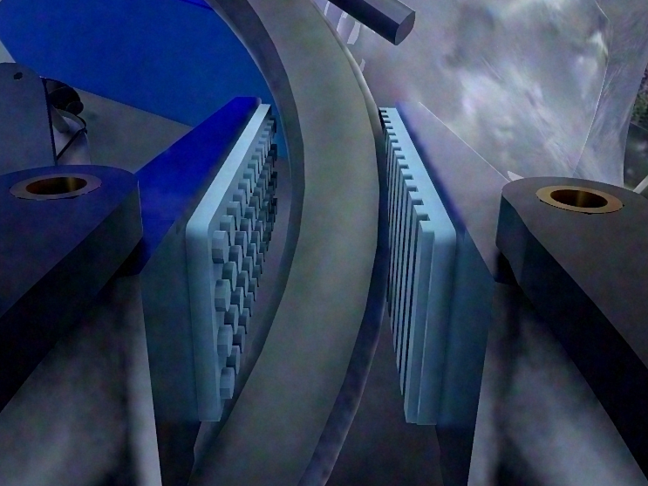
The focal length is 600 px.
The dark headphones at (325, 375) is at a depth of 7.4 cm.
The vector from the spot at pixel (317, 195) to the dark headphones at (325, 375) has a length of 2.6 cm.
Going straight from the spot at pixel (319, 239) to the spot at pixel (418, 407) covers 2.8 cm.
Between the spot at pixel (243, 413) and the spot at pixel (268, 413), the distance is 0.3 cm.
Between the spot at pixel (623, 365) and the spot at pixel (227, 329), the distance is 4.2 cm.
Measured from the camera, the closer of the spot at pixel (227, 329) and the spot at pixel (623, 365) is the spot at pixel (623, 365).
